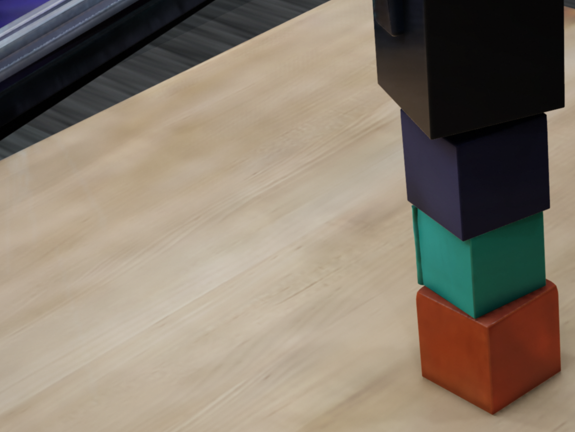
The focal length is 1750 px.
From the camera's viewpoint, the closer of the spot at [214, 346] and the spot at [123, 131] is the spot at [214, 346].
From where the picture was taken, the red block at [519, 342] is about 84.6 centimetres away.
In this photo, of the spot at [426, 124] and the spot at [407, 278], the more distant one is the spot at [407, 278].
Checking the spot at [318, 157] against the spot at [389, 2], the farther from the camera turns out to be the spot at [318, 157].
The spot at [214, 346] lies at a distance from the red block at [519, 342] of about 17.3 centimetres.
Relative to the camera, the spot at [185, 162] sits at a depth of 111.5 centimetres.
